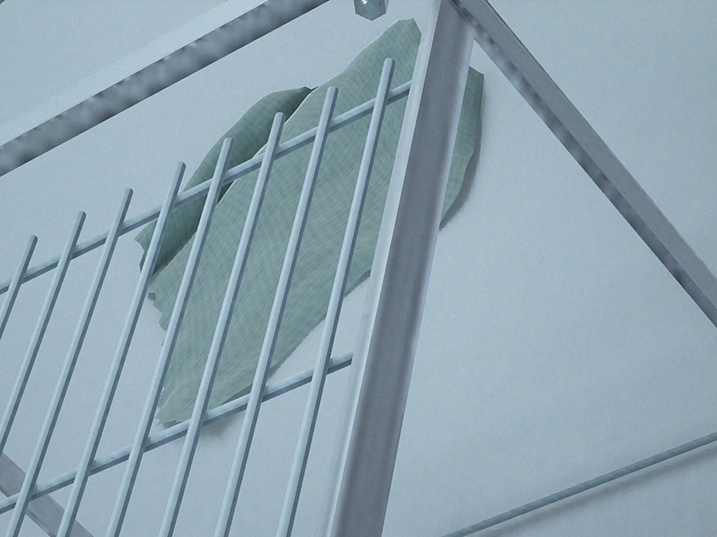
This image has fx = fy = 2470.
* **the metal wire shelf near (398,284) camera range (centimeters):** 51.0
* **the spot at (216,234)-the spot at (289,283) closer to camera:** spot at (289,283)
* **distance camera to the spot at (345,278) (centimeters):** 52.9
